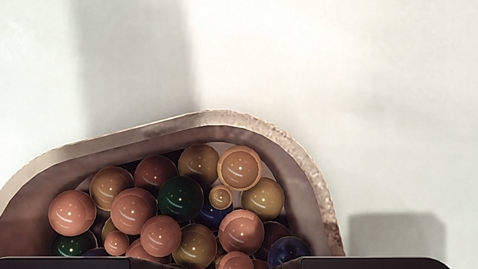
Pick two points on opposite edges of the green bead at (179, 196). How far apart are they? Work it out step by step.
True size: about 1.7 cm
Edges: (160, 187), (201, 208)
Size in pixels = sqrt((201 - 160)^2 + (208 - 187)^2) = 46 px
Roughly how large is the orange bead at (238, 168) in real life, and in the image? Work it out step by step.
True size: about 1.7 cm
Edges: (223, 184), (255, 152)
Size in pixels = sqrt((255 - 223)^2 + (184 - 152)^2) = 45 px
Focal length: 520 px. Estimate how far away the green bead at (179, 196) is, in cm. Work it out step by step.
Distance from the camera = focal length * true size / size in pixels = 520 * 1.7 / 46 = 19.2 cm
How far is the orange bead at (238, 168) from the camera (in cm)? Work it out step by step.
Distance from the camera = focal length * true size / size in pixels = 520 * 1.7 / 45 = 19.6 cm
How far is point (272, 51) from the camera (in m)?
0.223
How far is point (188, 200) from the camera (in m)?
0.188
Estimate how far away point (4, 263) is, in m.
0.093
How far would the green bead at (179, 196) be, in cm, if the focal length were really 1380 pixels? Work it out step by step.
Distance from the camera = focal length * true size / size in pixels = 1380 * 1.7 / 46 = 51.0 cm
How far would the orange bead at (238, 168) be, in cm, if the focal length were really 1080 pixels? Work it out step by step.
Distance from the camera = focal length * true size / size in pixels = 1080 * 1.7 / 45 = 40.8 cm
